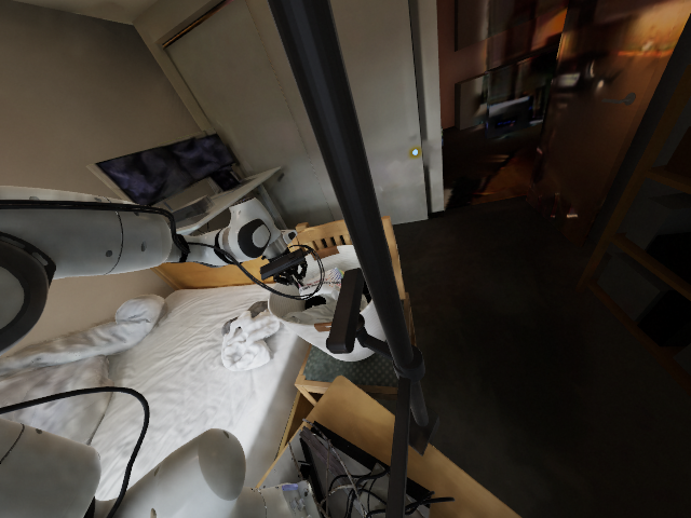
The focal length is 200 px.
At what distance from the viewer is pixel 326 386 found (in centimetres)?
82.2

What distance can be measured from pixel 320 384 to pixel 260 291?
2.554 ft

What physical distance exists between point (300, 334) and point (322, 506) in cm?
38.4

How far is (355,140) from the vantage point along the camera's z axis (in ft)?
0.480

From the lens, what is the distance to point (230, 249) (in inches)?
19.22

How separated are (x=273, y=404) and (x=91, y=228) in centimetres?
86.9

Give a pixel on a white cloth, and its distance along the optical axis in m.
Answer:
[245, 356], 0.951 m

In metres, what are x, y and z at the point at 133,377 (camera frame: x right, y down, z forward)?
(-1.188, 0.662, 1.147)

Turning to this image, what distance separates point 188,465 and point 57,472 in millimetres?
112

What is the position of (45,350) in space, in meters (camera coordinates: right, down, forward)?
(-1.710, 0.521, 1.170)

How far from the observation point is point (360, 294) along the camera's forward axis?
370mm

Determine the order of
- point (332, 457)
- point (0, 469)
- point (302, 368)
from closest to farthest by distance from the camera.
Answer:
point (0, 469), point (332, 457), point (302, 368)

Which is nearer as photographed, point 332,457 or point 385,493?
point 385,493

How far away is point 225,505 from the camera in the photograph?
25.2 cm

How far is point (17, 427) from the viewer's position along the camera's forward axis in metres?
0.189

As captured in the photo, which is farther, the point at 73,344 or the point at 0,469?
the point at 73,344

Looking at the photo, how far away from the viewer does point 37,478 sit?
0.178 metres

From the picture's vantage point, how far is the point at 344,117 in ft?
0.447
